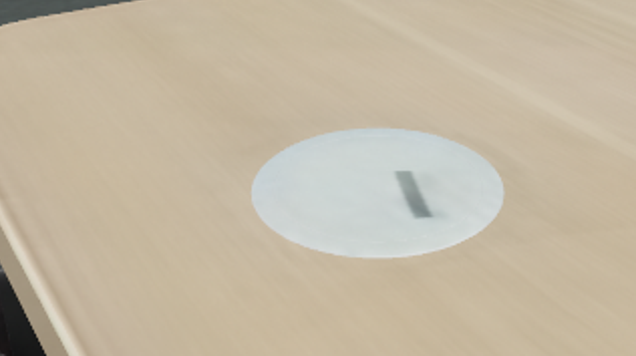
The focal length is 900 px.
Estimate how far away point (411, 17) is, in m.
0.394
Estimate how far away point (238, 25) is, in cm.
38.0
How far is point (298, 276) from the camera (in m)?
0.224
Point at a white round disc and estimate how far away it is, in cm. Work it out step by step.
Pixel: (423, 186)
Opposite edges: (252, 193), (502, 193)
Size in pixels = 502 - 252 = 250 px
Actual size ≈ 7.2 cm
Depth = focal length · actual size / size in pixels = 900 · 7.2 / 250 = 25.9 cm
